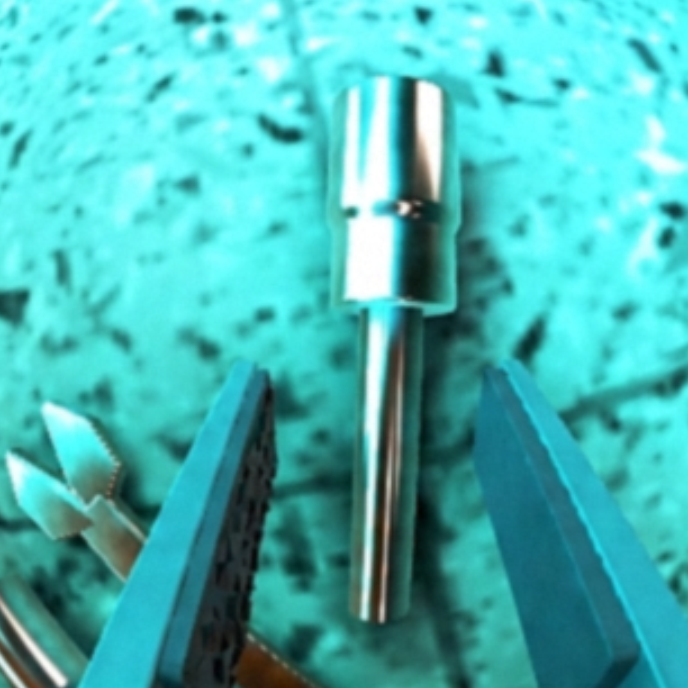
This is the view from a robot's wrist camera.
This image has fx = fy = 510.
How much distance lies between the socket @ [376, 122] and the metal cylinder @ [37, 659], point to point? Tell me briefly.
Approximately 13.4 cm.
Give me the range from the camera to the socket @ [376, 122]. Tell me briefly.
I'd say 8.4 cm.
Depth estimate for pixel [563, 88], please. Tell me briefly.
Around 11.0 cm.
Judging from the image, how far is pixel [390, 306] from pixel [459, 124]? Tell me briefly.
Somewhere around 5.3 cm.
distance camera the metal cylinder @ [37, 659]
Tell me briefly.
The camera is 8.6 cm from the metal cylinder @ [37, 659].
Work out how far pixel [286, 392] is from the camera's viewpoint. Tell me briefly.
10.7 cm from the camera.
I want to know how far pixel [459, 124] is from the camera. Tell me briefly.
11.0 cm, roughly.
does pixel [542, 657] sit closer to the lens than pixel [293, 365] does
Yes
